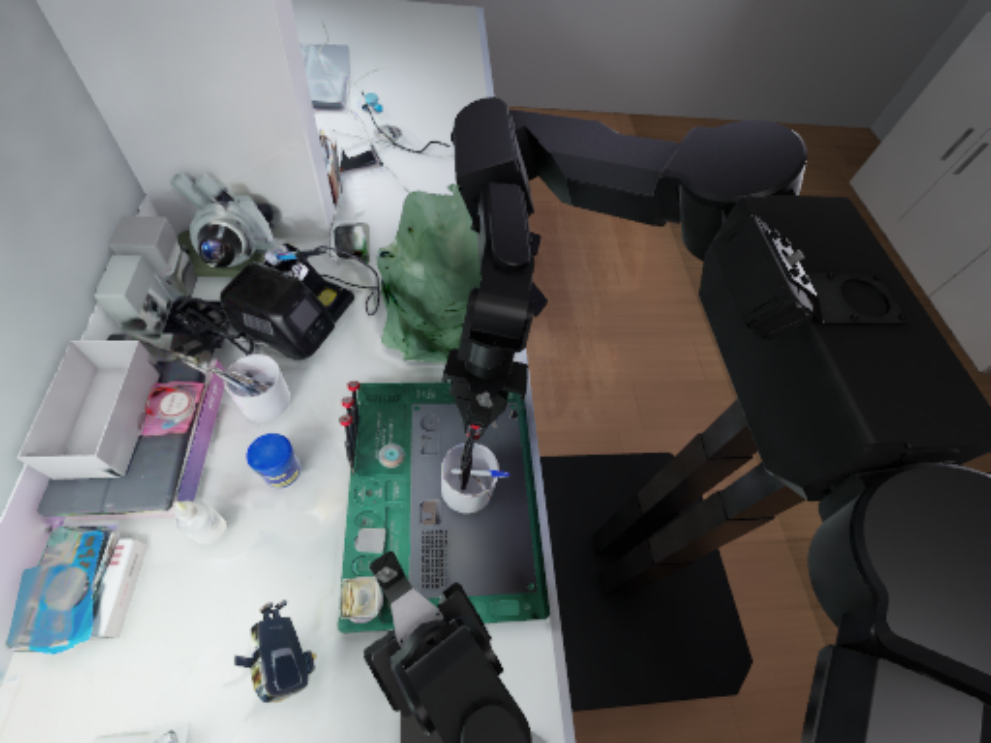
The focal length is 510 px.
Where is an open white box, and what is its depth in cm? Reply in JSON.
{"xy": [97, 413], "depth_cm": 77.3}
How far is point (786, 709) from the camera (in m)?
1.374
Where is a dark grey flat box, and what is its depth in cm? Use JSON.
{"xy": [138, 484], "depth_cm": 72.4}
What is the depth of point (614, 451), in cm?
173.8
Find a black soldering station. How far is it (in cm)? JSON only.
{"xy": [266, 316], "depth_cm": 84.6}
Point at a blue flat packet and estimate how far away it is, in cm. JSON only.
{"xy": [51, 614], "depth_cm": 63.6}
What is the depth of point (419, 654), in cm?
44.0
